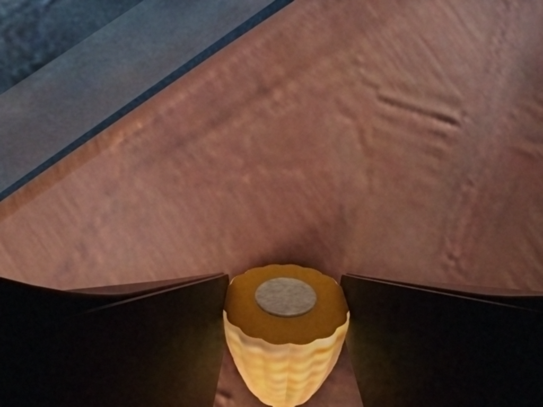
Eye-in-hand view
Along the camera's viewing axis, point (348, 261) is 11 centimeters out.
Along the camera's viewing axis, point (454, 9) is 11 centimeters out.
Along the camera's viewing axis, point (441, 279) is 11 centimeters out.
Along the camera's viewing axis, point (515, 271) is 11 centimeters out.
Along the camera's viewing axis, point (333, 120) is 11 centimeters out.
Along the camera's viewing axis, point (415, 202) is 11 centimeters out.
